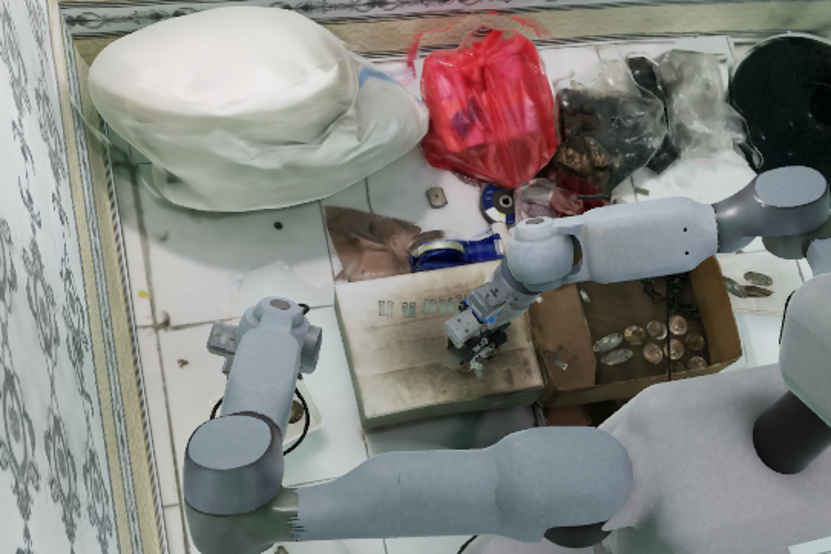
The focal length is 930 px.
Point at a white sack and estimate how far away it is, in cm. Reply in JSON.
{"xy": [261, 98], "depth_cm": 144.9}
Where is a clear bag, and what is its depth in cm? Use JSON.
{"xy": [620, 102], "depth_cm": 194.6}
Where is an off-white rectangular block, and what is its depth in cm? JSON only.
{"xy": [407, 373], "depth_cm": 162.6}
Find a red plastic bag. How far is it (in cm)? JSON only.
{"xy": [491, 68], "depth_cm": 176.7}
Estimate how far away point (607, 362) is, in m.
1.835
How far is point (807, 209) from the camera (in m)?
1.236
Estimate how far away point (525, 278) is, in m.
1.306
